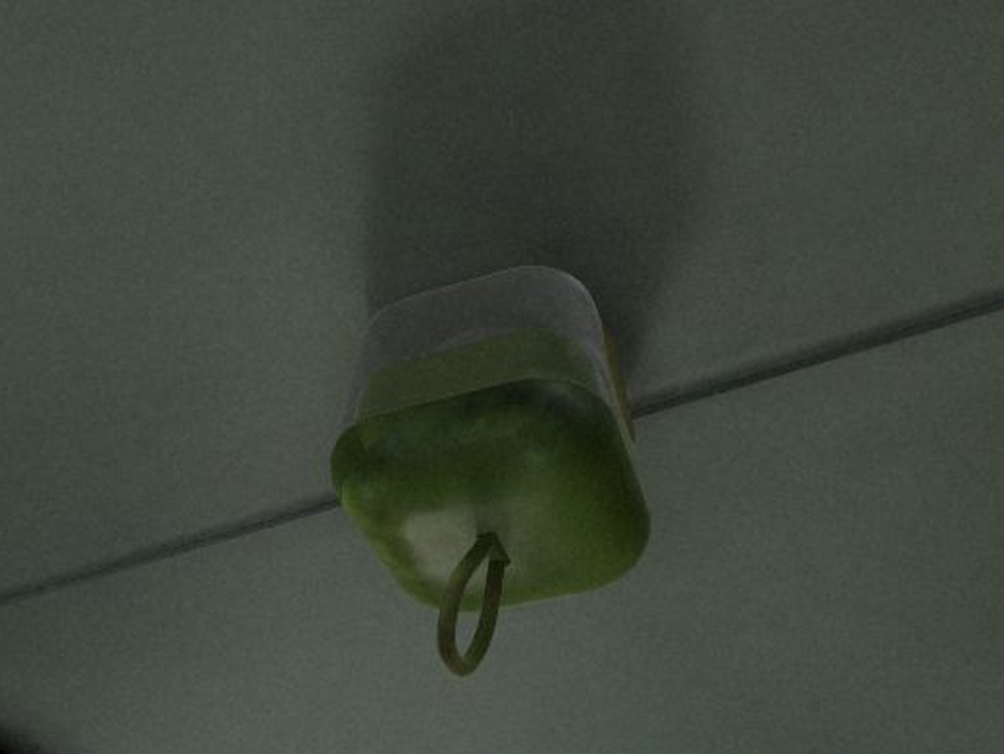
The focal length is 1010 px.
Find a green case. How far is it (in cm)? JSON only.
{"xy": [536, 456], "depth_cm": 14.4}
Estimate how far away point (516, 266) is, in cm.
17.3
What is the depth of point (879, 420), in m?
0.20
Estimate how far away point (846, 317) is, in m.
0.18
